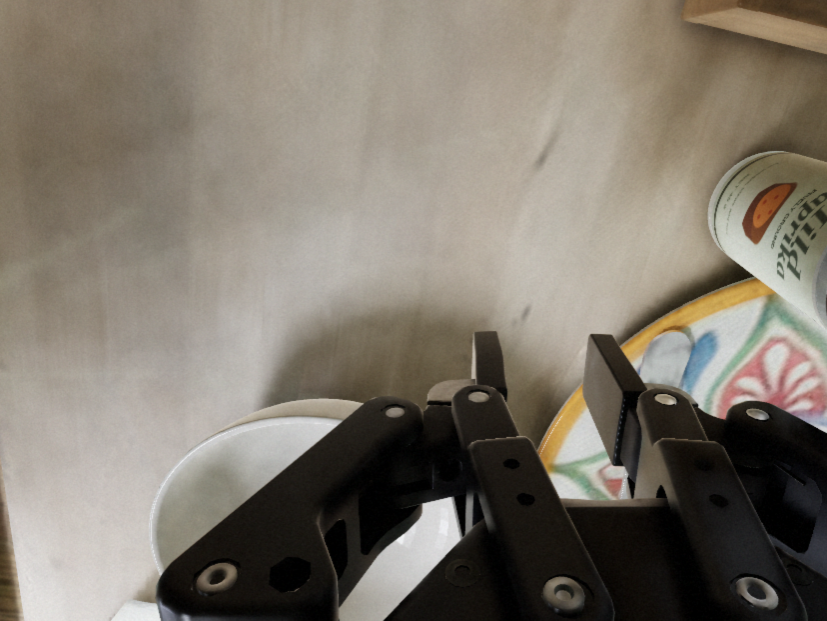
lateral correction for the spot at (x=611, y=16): right
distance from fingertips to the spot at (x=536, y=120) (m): 0.10
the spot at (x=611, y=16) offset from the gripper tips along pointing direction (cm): 8
